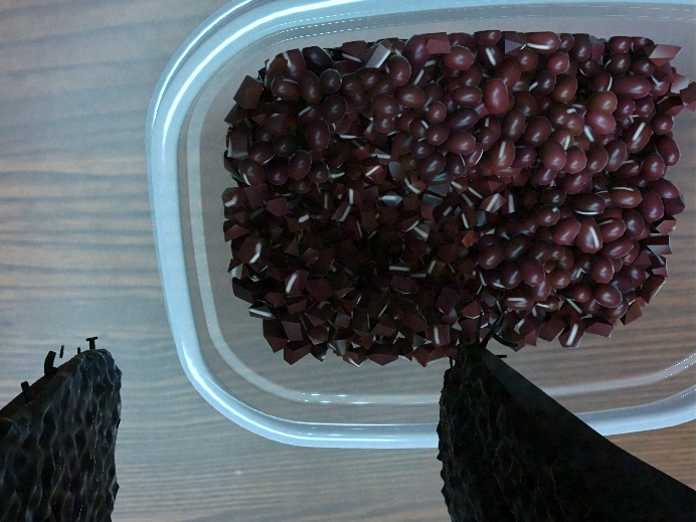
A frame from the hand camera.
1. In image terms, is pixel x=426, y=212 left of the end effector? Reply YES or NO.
NO
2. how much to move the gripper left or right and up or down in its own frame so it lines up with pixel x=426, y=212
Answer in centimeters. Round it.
right: 4, down: 2
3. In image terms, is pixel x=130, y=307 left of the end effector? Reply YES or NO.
YES
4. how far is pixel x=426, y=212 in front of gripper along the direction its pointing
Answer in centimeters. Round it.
9
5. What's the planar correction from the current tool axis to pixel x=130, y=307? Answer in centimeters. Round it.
left: 6, down: 7
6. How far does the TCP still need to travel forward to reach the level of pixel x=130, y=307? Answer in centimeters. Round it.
11
